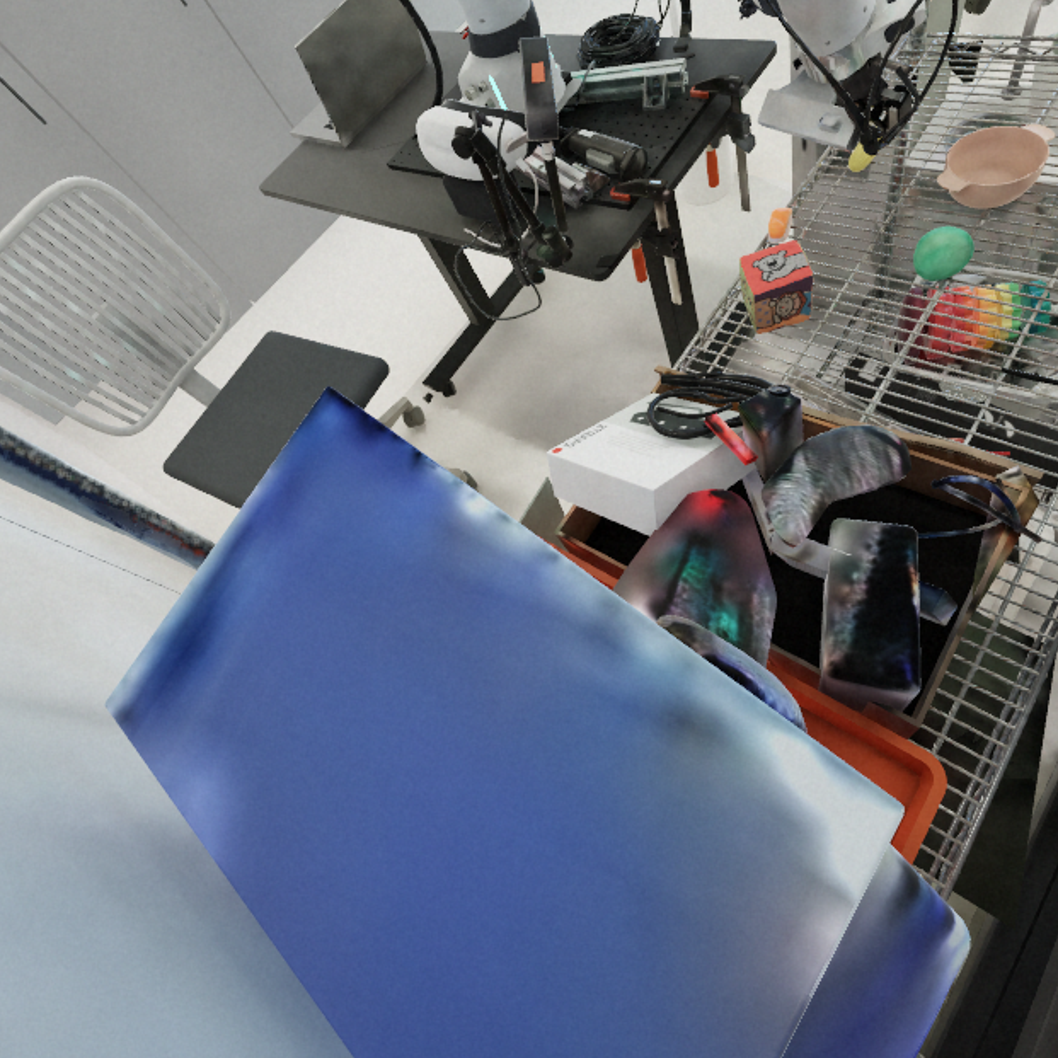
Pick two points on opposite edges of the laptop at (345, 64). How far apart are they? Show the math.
Real size ≈ 23.4 cm
Edge pixels: (311, 30), (386, 105)
Size in the image = sqrt((386 - 311)^2 + (105 - 30)^2) = 106 px
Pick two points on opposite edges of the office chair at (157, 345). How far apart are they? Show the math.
Real size ≈ 45.7 cm
Edge pixels: (102, 432), (204, 272)
Size in the image = sqrt((204 - 102)^2 + (432 - 272)^2) = 190 px
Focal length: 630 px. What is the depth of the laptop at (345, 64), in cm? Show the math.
Distance from the camera = focal length * real size / size in the image = 630 * 23.4 / 106 = 139.1 cm
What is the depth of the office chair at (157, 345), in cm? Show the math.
Distance from the camera = focal length * real size / size in the image = 630 * 45.7 / 190 = 151.5 cm
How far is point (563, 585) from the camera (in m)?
0.243
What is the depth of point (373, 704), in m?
0.250
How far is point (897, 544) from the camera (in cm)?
46.2
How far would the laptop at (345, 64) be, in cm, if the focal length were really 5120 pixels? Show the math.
Distance from the camera = focal length * real size / size in the image = 5120 * 23.4 / 106 = 1130.3 cm
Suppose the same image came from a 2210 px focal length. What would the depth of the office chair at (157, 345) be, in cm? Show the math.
Distance from the camera = focal length * real size / size in the image = 2210 * 45.7 / 190 = 531.6 cm
